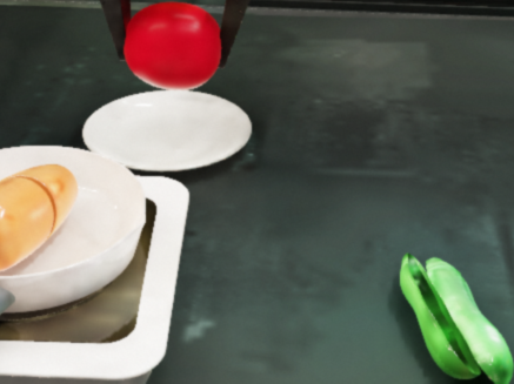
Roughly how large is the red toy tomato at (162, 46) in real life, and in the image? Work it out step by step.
Real size ≈ 5.2 cm
Edge pixels: (124, 46), (221, 46)
Apparent size = 221 - 124 = 97 px
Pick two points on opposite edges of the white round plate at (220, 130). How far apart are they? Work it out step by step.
Real size ≈ 9.9 cm
Edge pixels: (82, 130), (251, 130)
Apparent size = 251 - 82 = 169 px
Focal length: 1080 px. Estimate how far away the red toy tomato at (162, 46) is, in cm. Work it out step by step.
Distance = focal length * real size / apparent size = 1080 * 5.2 / 97 = 57.9 cm
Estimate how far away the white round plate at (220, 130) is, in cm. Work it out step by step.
Distance = focal length * real size / apparent size = 1080 * 9.9 / 169 = 63.3 cm
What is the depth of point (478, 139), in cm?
62.9
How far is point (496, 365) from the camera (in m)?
0.432
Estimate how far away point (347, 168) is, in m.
0.605
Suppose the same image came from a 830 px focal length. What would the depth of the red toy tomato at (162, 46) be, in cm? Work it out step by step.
Distance = focal length * real size / apparent size = 830 * 5.2 / 97 = 44.5 cm
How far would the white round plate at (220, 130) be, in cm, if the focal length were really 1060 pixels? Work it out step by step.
Distance = focal length * real size / apparent size = 1060 * 9.9 / 169 = 62.1 cm
